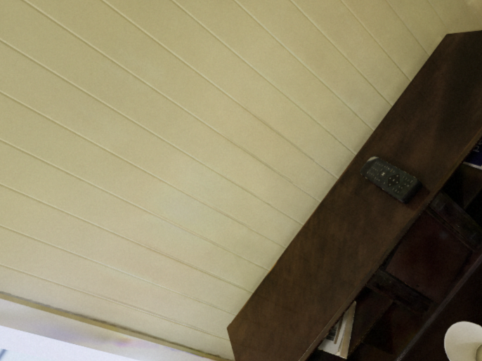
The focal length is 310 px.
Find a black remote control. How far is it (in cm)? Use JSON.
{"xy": [387, 178], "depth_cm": 68.3}
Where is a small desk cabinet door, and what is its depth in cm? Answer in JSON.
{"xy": [418, 266], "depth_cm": 67.7}
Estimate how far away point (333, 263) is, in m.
0.715
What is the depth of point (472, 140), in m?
0.605
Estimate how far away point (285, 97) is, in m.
0.762
